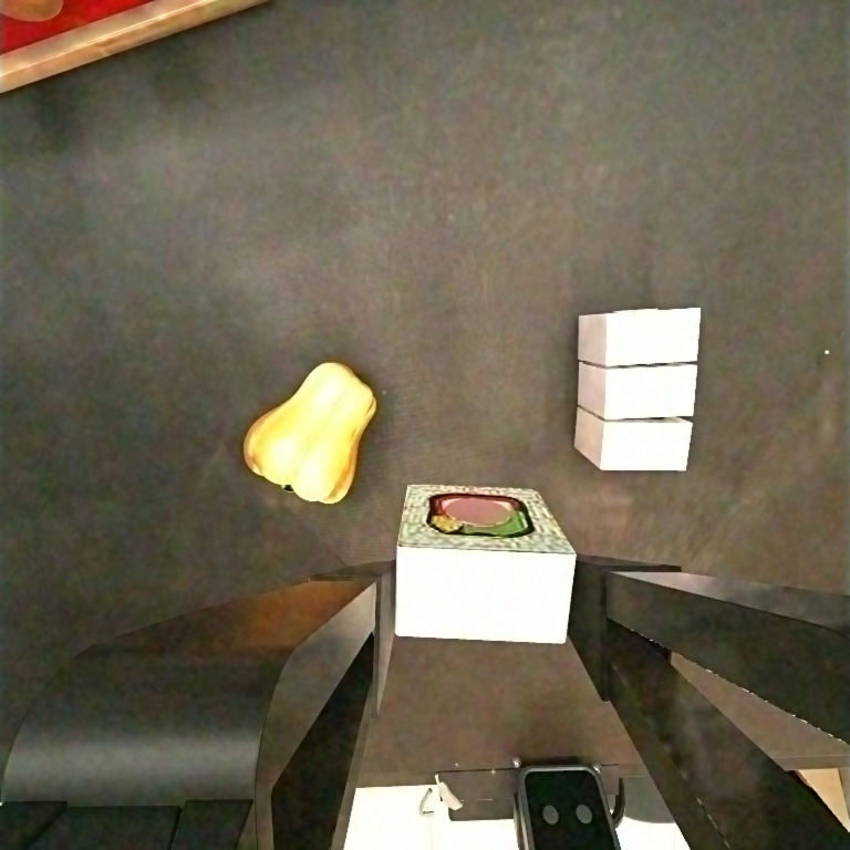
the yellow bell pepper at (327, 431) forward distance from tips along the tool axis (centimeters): 7.7
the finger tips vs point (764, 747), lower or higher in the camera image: higher
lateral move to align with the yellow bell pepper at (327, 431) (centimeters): left 5.4
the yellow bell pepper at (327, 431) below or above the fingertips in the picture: above
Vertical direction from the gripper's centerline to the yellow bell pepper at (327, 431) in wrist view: up
